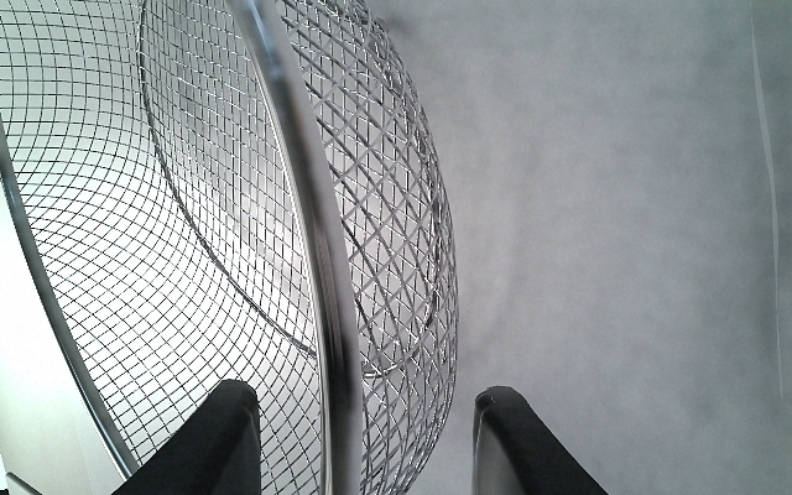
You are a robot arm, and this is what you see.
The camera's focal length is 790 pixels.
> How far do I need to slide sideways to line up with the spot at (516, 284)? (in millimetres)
Right 34 mm
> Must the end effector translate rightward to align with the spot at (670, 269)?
Yes
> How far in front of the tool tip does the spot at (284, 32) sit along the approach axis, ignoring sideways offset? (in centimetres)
1.9 cm
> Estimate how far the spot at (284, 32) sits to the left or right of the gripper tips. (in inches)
Left 0.5 in
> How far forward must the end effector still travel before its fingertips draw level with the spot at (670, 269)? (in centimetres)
2.9 cm
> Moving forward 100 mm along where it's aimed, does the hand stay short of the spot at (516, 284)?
No
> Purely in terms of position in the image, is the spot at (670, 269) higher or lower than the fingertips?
Higher
